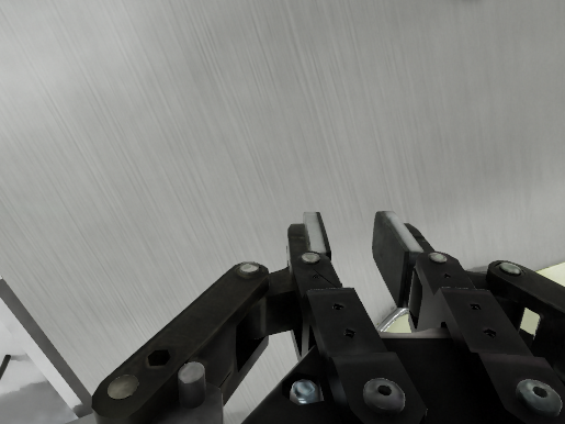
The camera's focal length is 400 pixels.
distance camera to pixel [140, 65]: 280 mm
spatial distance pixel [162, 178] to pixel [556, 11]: 332 mm
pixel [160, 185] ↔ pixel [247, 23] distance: 139 mm
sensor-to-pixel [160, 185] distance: 319 mm
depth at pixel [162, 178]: 317 mm
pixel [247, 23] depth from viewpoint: 280 mm
